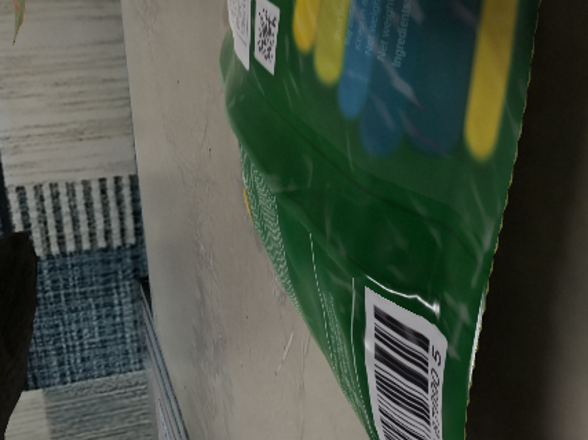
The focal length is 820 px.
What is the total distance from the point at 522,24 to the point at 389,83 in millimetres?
28

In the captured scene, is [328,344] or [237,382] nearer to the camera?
[328,344]

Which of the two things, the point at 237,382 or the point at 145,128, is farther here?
the point at 145,128

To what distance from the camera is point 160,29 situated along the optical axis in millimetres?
431

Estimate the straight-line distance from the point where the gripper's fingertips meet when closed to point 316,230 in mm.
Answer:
27

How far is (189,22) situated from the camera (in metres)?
0.355

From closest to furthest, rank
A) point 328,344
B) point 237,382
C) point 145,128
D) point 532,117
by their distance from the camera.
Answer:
point 532,117 < point 328,344 < point 237,382 < point 145,128

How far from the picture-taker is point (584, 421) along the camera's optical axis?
11.9cm

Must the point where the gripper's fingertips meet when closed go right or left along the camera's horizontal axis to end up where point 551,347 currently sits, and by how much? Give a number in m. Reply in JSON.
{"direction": "right", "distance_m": 0.037}

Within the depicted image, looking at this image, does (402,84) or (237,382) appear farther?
(237,382)

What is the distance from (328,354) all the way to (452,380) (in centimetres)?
5.2

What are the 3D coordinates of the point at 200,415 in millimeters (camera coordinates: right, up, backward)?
(-58, -121, -506)

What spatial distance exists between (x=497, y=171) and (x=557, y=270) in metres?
0.030

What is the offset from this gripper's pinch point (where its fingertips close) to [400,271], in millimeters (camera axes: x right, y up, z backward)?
(12, 1, -10)

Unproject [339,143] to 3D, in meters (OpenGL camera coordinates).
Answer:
(0.007, 0.012, -0.127)

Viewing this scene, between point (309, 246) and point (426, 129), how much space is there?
0.149ft

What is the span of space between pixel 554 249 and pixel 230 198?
0.715ft

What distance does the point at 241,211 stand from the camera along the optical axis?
12.29 inches

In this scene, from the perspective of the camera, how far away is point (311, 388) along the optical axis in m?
0.255

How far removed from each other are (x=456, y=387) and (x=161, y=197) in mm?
428

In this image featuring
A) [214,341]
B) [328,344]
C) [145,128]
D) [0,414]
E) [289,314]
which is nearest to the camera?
[0,414]

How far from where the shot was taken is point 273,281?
0.924ft

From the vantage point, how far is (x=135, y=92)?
57.3 cm

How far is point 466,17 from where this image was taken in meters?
0.099

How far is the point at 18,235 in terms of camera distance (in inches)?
4.06

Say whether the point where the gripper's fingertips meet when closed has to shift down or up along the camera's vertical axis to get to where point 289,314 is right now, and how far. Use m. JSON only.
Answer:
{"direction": "down", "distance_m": 0.022}

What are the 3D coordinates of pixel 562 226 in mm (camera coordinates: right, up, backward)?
(39, -1, -117)
